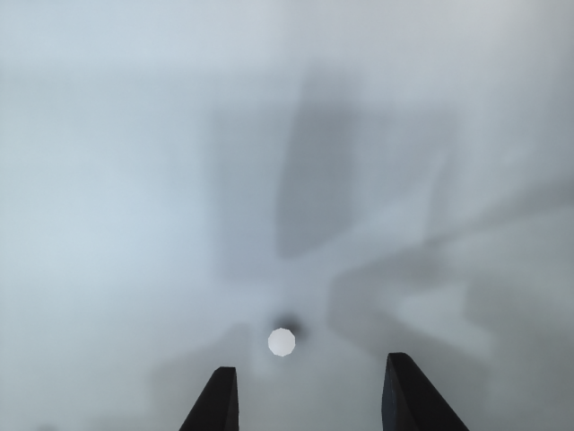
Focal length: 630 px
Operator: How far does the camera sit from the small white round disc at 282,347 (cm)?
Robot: 12.7
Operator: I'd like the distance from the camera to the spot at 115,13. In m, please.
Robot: 0.098
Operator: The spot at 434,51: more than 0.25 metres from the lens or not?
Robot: no
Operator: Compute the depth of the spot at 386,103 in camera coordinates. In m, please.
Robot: 0.106
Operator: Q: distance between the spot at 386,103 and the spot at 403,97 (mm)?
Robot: 3
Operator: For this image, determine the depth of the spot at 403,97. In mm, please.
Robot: 105
